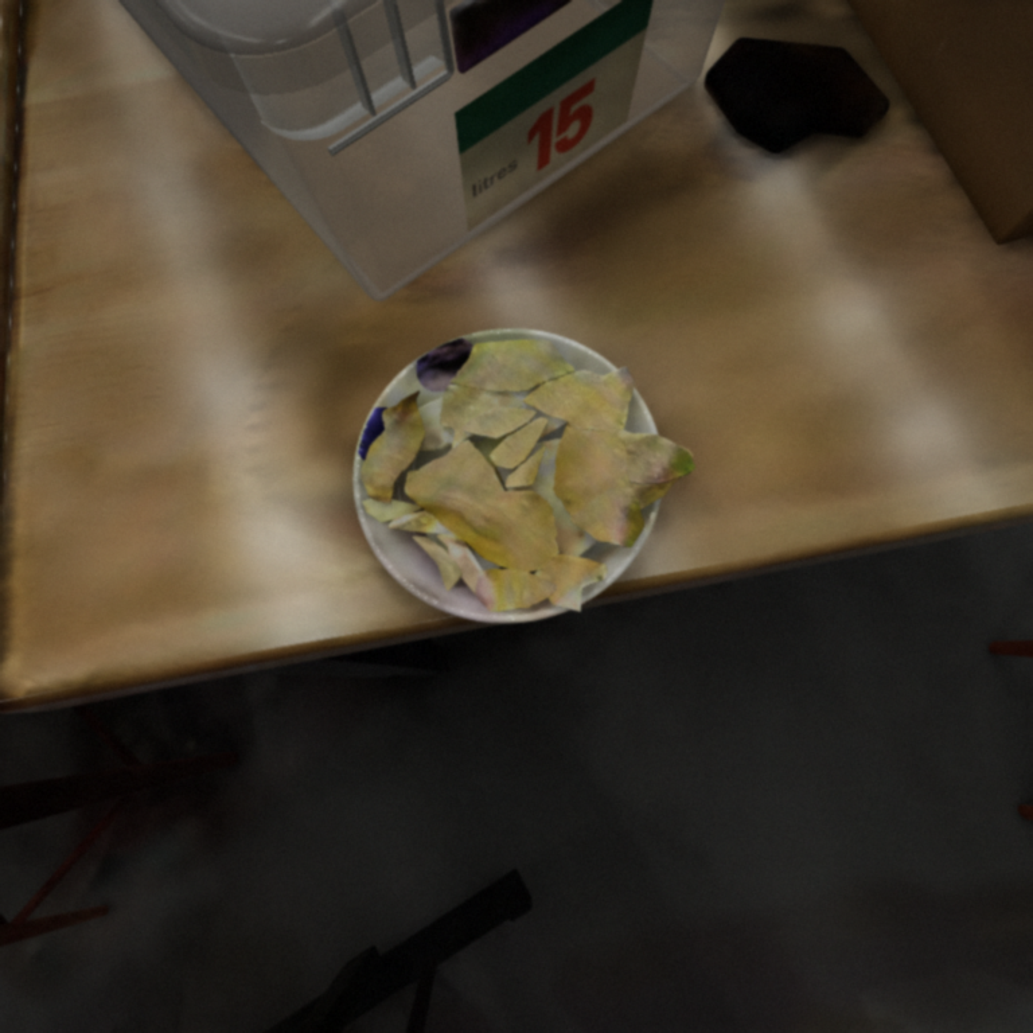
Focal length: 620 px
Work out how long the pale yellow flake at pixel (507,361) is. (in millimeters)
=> Around 51 mm, longest side.
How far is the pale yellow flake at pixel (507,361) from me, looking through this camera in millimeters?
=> That's 284 mm.
